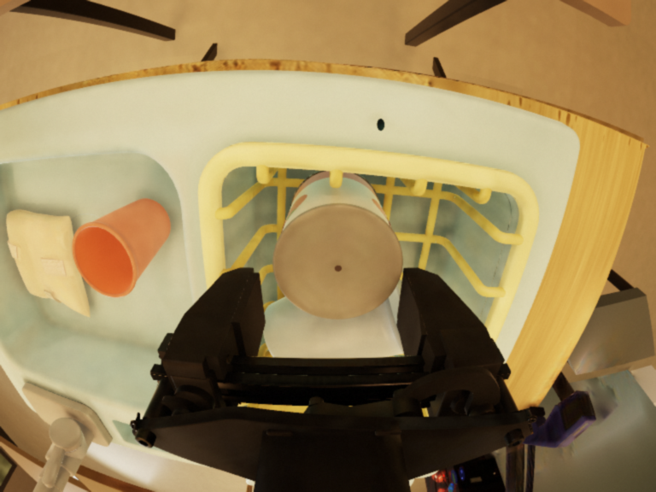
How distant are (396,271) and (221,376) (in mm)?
68

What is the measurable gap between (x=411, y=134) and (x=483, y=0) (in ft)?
1.424

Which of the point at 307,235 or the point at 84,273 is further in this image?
the point at 84,273

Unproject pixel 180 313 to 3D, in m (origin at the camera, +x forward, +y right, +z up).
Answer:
(0.213, -0.103, -0.048)

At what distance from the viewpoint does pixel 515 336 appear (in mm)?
147

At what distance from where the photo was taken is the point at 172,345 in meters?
0.077

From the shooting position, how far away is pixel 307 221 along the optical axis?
0.107 metres

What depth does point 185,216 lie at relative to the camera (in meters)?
0.120

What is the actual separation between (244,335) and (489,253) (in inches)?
4.46

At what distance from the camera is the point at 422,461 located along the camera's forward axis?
67 mm

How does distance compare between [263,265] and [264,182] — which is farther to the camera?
[263,265]

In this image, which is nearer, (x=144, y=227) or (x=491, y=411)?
(x=491, y=411)

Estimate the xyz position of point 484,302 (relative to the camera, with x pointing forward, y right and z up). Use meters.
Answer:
(0.143, 0.074, -0.027)

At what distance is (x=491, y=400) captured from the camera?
0.230ft

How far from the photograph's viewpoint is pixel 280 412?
6.1cm

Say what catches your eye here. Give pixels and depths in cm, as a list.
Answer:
- cylindrical container [340,254]: 11.1 cm
- cloth pouch [45,248]: 17.1 cm
- yellow dish rack [298,156]: 10.4 cm
- orange-red cup [130,233]: 13.7 cm

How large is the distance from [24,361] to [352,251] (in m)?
0.285

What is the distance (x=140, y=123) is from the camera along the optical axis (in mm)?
104
